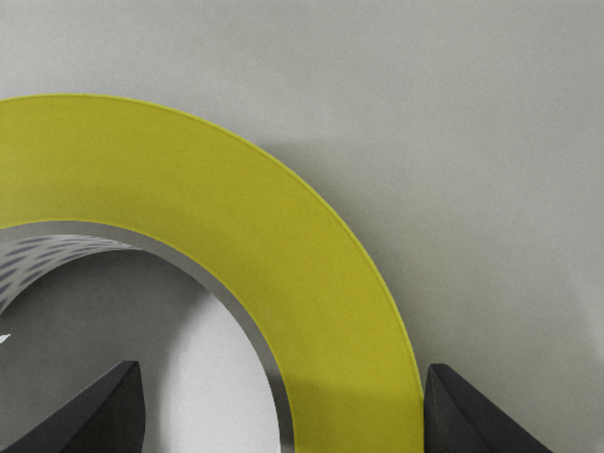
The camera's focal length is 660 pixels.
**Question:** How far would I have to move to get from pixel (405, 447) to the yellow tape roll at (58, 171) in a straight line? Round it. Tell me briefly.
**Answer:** About 8 cm apart.

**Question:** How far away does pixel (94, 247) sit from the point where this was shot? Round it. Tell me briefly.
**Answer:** It's 15 cm away.

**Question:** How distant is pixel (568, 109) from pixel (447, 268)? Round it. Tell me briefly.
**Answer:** Best guess: 5 cm.

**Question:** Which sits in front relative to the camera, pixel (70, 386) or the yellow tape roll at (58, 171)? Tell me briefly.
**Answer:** The closer one is the yellow tape roll at (58, 171).

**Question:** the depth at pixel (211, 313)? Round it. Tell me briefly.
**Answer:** Roughly 16 cm.

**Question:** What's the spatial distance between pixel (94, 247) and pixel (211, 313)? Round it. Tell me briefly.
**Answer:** Best guess: 3 cm.

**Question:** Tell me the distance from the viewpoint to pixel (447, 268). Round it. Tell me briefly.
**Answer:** Maybe 16 cm.

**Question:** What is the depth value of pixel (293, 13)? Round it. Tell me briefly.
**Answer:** The depth is 17 cm.

